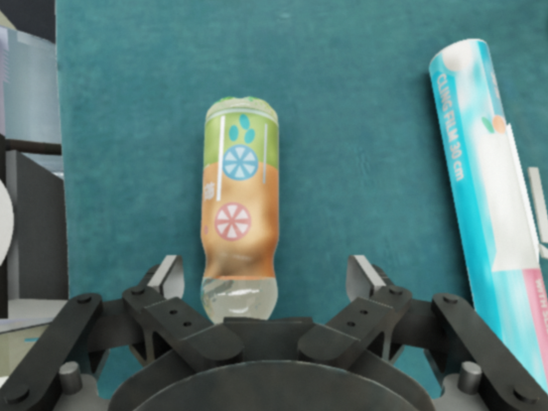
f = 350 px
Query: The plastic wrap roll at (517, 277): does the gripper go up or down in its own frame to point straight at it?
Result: down
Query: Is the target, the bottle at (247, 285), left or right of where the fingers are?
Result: left
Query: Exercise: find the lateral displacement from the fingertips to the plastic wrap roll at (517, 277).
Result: 0.183 meters right
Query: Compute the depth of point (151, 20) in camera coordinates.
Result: 0.358 meters
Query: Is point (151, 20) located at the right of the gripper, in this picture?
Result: no
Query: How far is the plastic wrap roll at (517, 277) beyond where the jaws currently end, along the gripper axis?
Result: 0.056 meters
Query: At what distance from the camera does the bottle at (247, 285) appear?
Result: 0.243 meters
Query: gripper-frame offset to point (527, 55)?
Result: 0.261 meters right, 0.134 meters up, 0.208 meters forward
